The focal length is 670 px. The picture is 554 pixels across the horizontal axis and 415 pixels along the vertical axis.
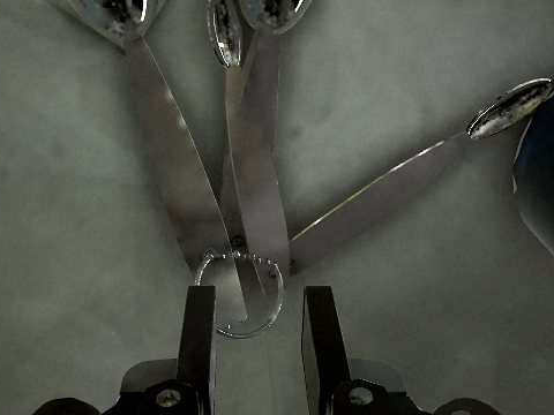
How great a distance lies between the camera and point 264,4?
0.18m

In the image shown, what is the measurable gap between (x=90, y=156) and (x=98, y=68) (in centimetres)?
2.8

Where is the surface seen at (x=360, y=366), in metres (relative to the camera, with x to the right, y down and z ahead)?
(0.018, 0.035, 0.148)

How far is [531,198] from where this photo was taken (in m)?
0.21

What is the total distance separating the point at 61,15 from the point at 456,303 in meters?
0.17

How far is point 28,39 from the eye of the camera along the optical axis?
187 mm

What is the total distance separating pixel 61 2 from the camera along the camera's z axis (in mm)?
191

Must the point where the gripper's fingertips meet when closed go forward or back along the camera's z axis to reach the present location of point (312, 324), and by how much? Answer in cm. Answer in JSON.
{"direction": "back", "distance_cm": 2.0}

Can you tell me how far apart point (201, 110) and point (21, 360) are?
0.12m

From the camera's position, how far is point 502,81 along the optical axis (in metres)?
0.21

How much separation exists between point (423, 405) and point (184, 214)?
13.2 centimetres

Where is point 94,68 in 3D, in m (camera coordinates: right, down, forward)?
(-0.053, -0.040, 0.194)

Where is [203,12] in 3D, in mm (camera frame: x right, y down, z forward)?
(-21, -55, 190)

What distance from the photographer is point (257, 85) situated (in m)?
0.20

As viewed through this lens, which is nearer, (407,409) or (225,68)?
(407,409)

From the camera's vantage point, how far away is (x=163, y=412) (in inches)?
4.98

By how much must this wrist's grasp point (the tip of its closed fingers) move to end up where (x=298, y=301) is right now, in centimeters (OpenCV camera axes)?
(1.2, 0.5, 6.4)

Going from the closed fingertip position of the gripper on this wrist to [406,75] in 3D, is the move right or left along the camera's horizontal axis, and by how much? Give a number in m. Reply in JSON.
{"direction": "right", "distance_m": 0.044}

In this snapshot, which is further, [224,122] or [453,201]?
[453,201]

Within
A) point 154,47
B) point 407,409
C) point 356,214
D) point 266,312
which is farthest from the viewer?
point 266,312

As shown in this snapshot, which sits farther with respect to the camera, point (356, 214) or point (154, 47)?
point (356, 214)

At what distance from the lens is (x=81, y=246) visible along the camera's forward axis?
22.0 centimetres

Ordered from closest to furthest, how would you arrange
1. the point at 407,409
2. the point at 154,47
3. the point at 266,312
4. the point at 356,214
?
the point at 407,409
the point at 154,47
the point at 356,214
the point at 266,312

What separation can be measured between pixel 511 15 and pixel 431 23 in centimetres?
2.4

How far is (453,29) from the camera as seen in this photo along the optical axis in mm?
201

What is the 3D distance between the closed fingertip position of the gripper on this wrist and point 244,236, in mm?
49

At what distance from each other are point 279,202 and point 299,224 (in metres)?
0.01
